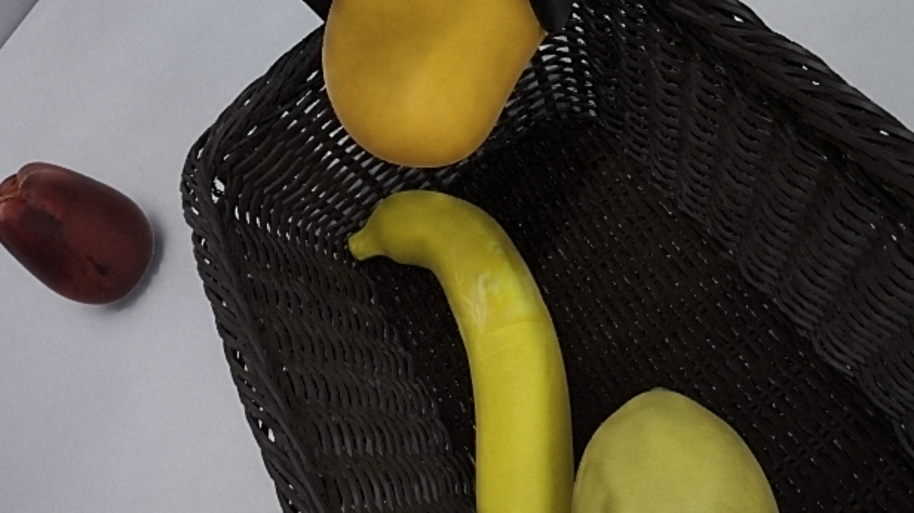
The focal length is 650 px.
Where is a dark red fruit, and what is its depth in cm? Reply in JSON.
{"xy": [48, 224], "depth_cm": 34.4}
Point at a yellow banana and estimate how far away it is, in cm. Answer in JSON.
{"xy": [524, 476], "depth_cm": 21.6}
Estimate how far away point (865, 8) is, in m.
0.277
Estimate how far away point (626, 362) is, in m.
0.252
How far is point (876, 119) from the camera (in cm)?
16.0
